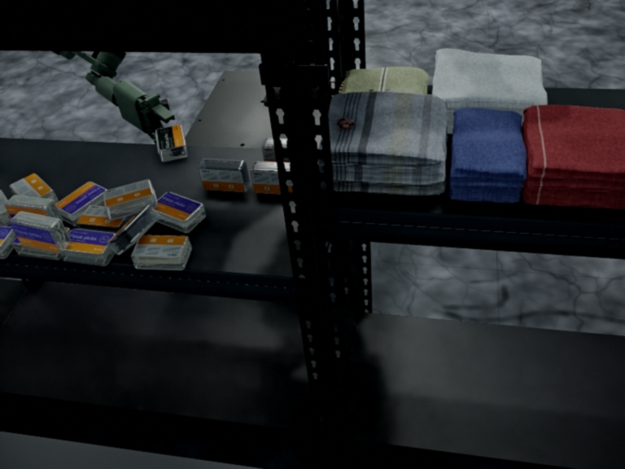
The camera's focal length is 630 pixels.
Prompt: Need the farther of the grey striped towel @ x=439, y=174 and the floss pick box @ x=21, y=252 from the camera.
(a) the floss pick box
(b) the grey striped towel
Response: (a)

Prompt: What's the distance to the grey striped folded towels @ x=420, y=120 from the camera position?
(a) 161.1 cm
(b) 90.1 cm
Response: (b)

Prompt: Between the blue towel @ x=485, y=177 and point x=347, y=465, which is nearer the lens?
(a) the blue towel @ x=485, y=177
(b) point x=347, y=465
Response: (a)

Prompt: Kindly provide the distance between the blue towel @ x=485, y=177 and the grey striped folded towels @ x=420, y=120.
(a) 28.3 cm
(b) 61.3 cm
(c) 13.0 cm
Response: (c)

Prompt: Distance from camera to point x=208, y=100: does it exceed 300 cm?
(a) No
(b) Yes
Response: (a)

